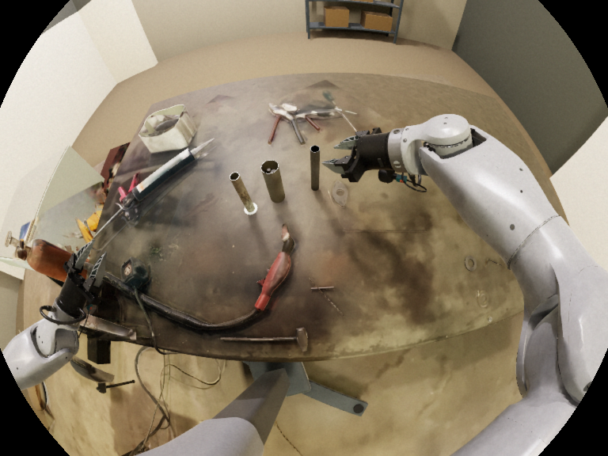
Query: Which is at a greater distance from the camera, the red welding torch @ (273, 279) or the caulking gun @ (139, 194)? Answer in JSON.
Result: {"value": "caulking gun"}
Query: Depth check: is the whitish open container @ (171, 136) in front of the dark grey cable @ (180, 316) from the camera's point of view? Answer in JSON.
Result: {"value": false}
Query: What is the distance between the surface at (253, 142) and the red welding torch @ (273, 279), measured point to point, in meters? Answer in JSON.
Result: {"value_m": 0.470}
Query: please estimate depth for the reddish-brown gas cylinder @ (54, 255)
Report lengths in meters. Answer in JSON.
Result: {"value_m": 0.441}
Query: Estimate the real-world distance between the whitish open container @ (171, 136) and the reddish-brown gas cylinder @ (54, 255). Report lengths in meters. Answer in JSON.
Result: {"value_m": 0.637}
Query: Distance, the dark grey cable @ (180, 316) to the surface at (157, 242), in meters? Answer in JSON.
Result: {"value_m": 0.246}
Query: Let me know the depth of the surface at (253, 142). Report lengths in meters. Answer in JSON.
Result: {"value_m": 0.708}
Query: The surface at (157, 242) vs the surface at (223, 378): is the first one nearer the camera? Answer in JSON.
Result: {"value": true}
